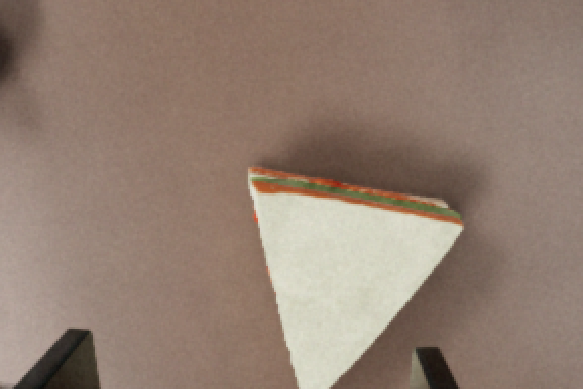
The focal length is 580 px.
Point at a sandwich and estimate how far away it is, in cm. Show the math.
Location: (345, 250)
Edge pixels: (274, 287), (453, 242)
Size in pixels = √((453 - 274)² + (287 - 242)²) = 185 px
Physical size ≈ 10.1 cm
Depth = focal length × physical size / size in pixels = 580 × 10.1 / 185 = 31.7 cm
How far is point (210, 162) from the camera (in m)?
0.350
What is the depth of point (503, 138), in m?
0.346
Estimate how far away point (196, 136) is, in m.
0.348
